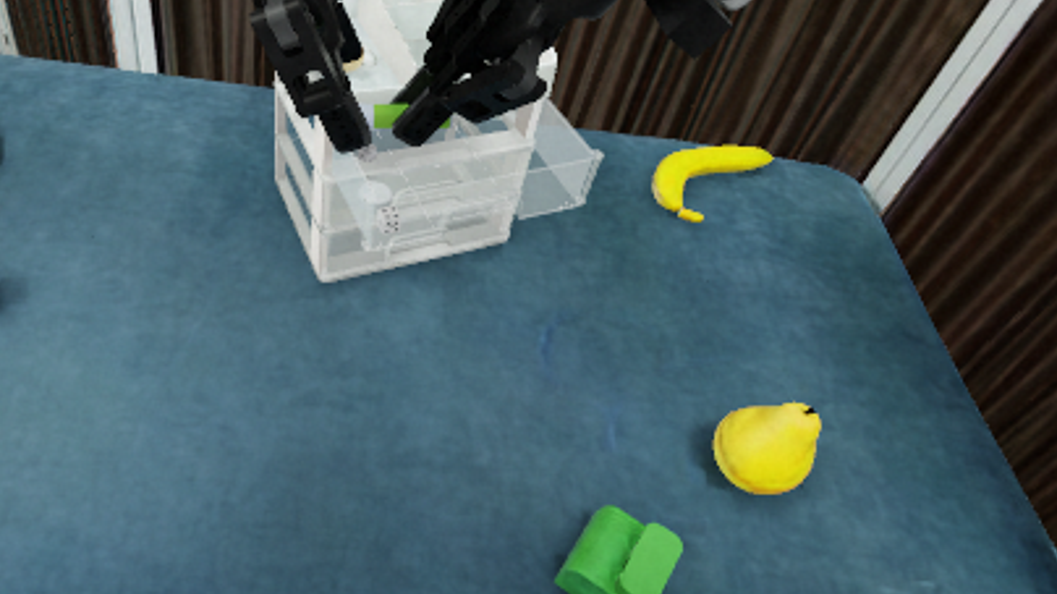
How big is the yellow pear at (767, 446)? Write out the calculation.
Actual size ≈ 7.1 cm
Opposite edges: (767, 405), (767, 493)
Size in pixels = 493 - 405 = 88 px
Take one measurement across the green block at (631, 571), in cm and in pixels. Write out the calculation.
Actual size ≈ 6.6 cm
Opposite edges: (578, 540), (661, 589)
Size in pixels = √((661 - 578)² + (589 - 540)²) = 96 px
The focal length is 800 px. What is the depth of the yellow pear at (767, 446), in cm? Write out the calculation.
Depth = focal length · actual size / size in pixels = 800 · 7.1 / 88 = 64.5 cm
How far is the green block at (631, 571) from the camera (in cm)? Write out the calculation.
Depth = focal length · actual size / size in pixels = 800 · 6.6 / 96 = 55.0 cm
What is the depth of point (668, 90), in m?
1.080
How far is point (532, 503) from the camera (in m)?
0.635
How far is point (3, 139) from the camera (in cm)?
86.2
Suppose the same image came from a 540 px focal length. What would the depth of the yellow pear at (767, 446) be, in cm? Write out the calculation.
Depth = focal length · actual size / size in pixels = 540 · 7.1 / 88 = 43.6 cm
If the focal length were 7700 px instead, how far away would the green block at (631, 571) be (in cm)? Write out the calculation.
Depth = focal length · actual size / size in pixels = 7700 · 6.6 / 96 = 529.4 cm
